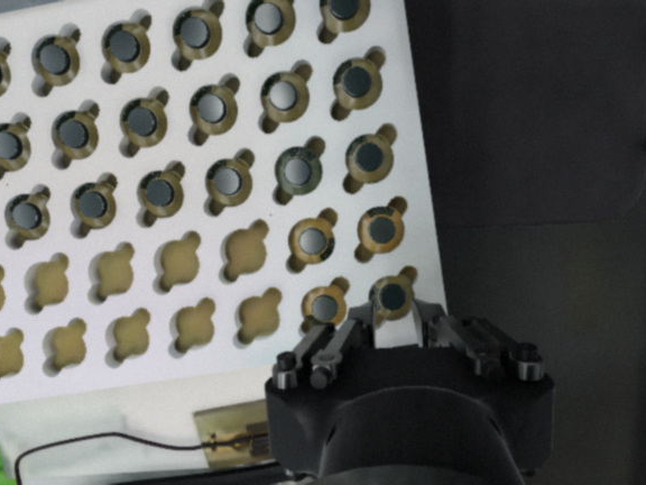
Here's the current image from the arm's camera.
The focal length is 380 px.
Prompt: Am I to the right of point [18, 294], meaning I should slide left?
[1] No [2] Yes
Response: 2

Prompt: Distance from the end of the fingers to point [278, 164], please.
[1] 7.1 inches [2] 3.0 inches [3] 4.6 inches [4] 1.9 inches
Response: 3

Prompt: The gripper should point straight at point [385, 177]. How far must it move in each in-plane direction?
[1] left by 0.2 inches and down by 3.1 inches [2] left by 0.2 inches and up by 3.1 inches
Response: 2

